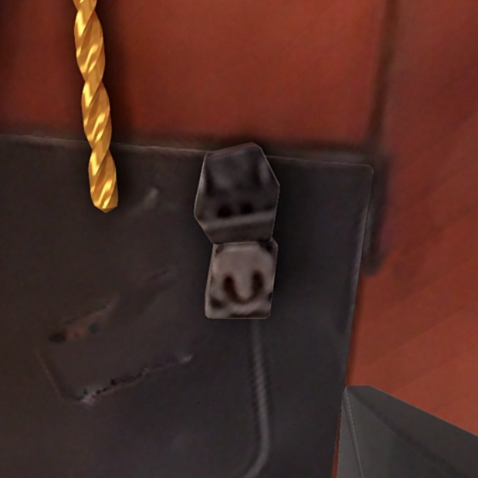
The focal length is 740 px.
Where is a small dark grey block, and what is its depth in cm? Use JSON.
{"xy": [248, 201], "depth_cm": 18.3}
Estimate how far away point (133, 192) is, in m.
0.196
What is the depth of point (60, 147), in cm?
19.4
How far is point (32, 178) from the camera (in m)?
0.196
